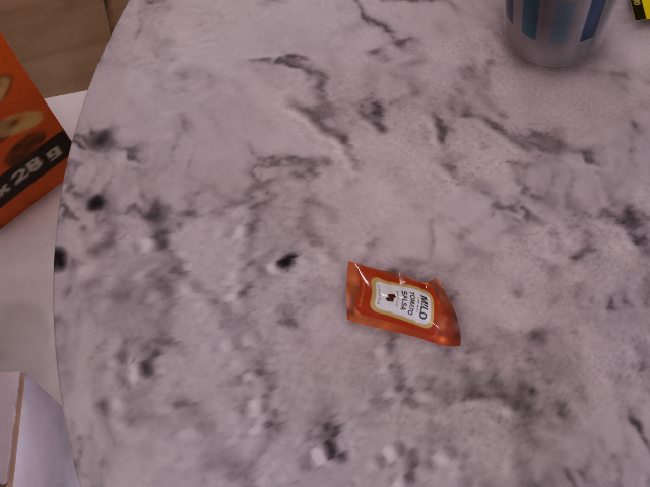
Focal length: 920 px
<question>Estimate depth: the sachet @ <440, 322>.</question>
<answer>Approximately 0.539 m.</answer>
<question>What is the longest measurement of the sachet @ <440, 322>?</question>
<answer>close to 0.067 m</answer>
